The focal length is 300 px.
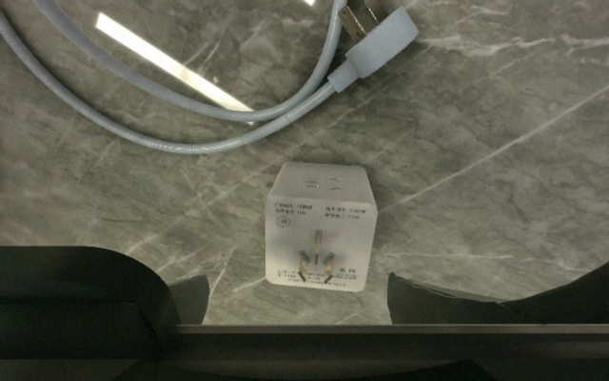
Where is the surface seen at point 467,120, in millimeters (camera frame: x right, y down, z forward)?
(103, -44, 188)

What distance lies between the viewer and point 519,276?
0.232 metres

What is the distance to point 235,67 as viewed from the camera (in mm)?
187

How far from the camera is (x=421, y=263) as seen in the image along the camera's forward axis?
0.771 feet

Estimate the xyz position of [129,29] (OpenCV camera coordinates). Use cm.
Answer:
(-10.7, -9.9, 18.3)

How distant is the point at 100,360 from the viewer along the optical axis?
1.4 cm

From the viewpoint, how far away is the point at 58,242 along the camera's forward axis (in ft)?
0.848

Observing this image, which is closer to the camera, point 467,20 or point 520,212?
point 467,20

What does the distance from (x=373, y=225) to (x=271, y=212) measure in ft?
0.180

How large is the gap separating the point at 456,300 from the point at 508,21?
0.165 metres

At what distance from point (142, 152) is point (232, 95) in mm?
82

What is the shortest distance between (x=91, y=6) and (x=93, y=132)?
0.081 m

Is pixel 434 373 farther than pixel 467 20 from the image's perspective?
No

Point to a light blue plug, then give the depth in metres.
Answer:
(381,45), 0.144 metres

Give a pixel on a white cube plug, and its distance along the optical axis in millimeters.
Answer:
(333, 245), 166 millimeters

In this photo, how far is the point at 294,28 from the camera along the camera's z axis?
17.5cm

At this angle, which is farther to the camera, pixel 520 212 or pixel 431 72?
pixel 520 212

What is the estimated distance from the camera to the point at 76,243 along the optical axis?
257 millimetres

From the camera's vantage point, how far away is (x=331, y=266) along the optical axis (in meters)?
0.160
